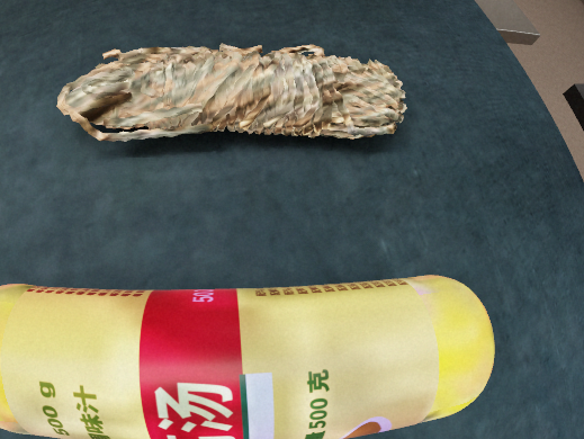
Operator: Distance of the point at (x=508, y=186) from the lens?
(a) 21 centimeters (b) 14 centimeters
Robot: (a) 21 centimeters
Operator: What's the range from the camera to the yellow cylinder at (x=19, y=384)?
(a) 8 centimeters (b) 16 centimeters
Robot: (a) 8 centimeters
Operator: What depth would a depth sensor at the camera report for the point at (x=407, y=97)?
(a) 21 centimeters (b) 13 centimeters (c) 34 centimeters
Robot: (a) 21 centimeters
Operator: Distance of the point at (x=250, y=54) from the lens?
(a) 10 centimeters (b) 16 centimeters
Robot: (b) 16 centimeters
